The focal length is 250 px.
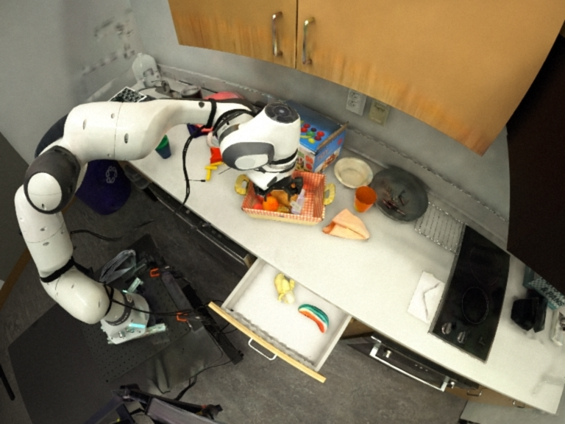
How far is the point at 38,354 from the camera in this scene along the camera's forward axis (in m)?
0.648

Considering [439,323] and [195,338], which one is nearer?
[439,323]

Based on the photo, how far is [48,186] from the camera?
0.271 meters

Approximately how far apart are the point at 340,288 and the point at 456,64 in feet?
2.246

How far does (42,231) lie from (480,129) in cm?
87.4

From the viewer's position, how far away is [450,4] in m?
0.227

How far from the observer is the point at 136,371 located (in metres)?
0.691

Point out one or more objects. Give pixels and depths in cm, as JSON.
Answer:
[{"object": "oven door", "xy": [356, 338], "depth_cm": 98.6}, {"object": "white paper", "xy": [424, 308], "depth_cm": 71.1}, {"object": "orange cup", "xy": [363, 193], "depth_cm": 89.0}, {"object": "dark grey round pan", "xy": [414, 199], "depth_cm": 92.4}]

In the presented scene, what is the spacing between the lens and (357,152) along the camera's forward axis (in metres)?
1.045

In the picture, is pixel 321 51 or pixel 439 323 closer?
pixel 321 51

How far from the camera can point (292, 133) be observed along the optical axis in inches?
19.09

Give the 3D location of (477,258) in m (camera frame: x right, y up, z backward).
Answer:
(0.779, -0.184, -0.783)

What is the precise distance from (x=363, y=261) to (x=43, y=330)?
1476 mm

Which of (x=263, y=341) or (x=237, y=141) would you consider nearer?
(x=237, y=141)

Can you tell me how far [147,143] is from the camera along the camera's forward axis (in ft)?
1.276

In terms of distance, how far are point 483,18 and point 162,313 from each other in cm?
102.7

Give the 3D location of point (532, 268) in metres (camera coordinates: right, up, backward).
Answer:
(0.332, -0.075, -0.208)

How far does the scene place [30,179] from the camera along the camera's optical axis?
253 mm
